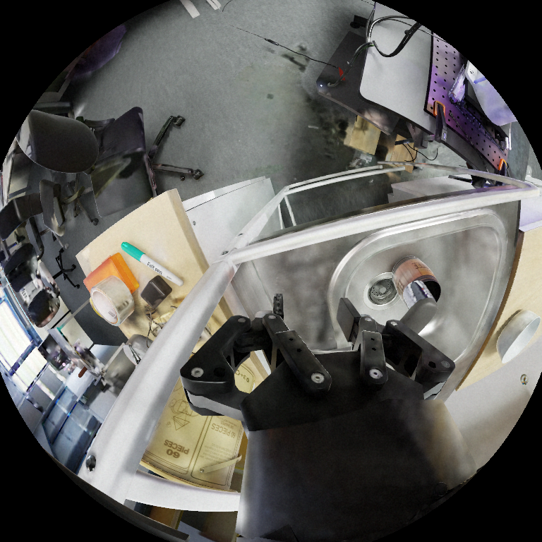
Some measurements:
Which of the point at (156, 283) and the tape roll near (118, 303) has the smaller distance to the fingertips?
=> point at (156, 283)
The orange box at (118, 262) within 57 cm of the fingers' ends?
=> Yes.
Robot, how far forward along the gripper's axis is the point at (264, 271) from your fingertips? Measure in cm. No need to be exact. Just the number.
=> 13
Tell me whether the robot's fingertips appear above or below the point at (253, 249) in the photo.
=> Below.
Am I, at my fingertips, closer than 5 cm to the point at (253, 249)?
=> No.
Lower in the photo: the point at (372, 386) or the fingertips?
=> The point at (372, 386).
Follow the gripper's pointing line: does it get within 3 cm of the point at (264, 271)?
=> No.
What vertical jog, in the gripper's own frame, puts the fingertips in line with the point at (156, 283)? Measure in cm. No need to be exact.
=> down by 3
